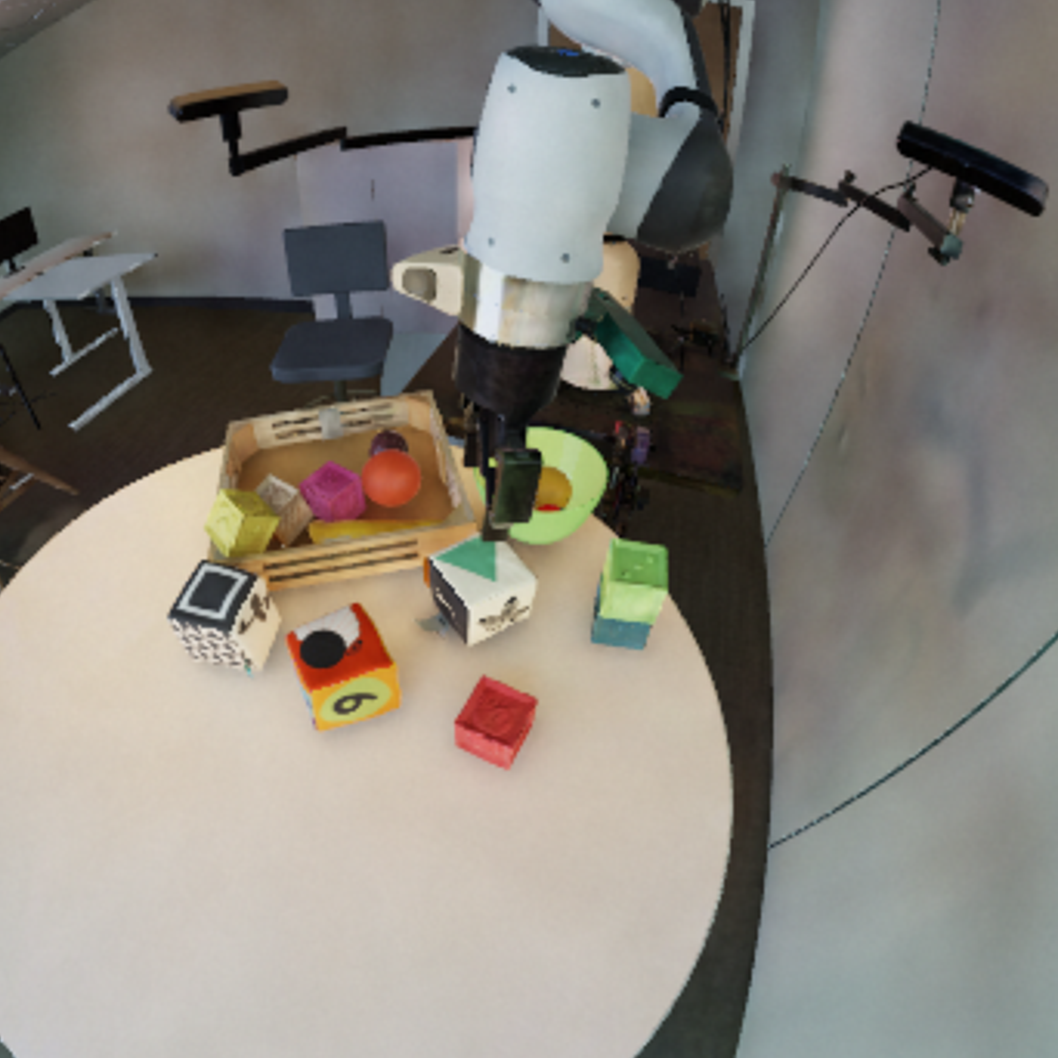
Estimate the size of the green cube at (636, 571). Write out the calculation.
Actual span: about 7.3 cm
Edge pixels: (629, 621), (640, 544)
Apparent span = sqrt((640 - 629)^2 + (621 - 544)^2) = 78 px
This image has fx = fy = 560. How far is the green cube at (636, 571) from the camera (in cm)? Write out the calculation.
Depth = focal length * actual span / apparent span = 560 * 7.3 / 78 = 52.4 cm
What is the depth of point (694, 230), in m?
0.325
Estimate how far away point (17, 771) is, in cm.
39.8
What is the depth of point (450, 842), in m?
0.405
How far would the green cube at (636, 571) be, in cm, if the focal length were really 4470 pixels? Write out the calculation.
Depth = focal length * actual span / apparent span = 4470 * 7.3 / 78 = 418.3 cm
